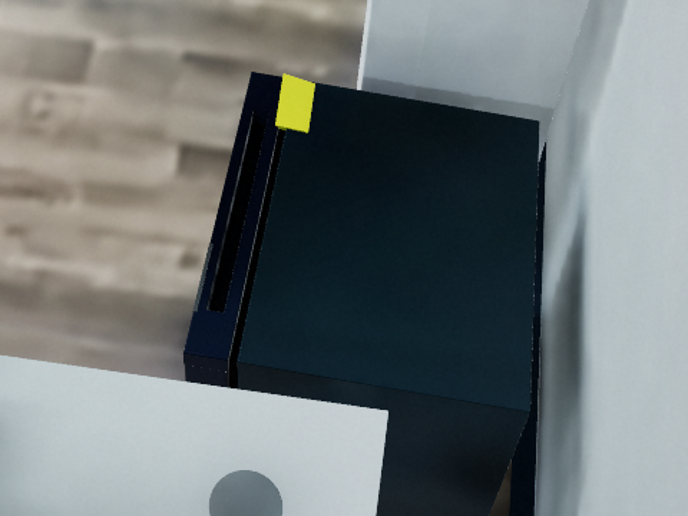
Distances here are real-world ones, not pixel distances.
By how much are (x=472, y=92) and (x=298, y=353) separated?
0.560 m

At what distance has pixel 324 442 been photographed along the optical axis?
4.432 feet

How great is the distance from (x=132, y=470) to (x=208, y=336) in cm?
41.9

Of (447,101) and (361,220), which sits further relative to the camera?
(447,101)

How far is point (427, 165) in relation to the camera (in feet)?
6.164

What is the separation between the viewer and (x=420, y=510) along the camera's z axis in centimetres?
196.0

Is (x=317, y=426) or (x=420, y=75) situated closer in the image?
(x=317, y=426)

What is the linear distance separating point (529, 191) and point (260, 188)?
33.1 centimetres

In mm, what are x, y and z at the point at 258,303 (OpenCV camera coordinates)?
(-98, 52, 1755)

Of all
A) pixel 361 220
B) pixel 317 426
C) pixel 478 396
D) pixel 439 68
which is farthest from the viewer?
pixel 439 68

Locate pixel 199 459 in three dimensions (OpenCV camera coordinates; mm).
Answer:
(-126, 176, 1333)

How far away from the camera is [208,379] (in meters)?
1.760

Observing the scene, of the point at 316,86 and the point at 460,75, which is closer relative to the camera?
the point at 316,86

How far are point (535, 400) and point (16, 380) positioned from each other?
0.993m

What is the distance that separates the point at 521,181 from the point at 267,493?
0.697 m

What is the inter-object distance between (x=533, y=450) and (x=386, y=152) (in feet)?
1.694

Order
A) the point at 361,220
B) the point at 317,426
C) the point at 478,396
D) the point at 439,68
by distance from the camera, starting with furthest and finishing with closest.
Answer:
the point at 439,68
the point at 361,220
the point at 478,396
the point at 317,426

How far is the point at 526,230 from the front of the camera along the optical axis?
184.0cm

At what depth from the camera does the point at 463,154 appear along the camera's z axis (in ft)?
6.213

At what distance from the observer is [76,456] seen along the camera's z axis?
1.326 m

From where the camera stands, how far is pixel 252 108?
189.3 cm

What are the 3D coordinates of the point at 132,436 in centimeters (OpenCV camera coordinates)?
(-18.6, 15.7, 134.0)

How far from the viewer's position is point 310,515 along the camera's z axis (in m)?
1.311
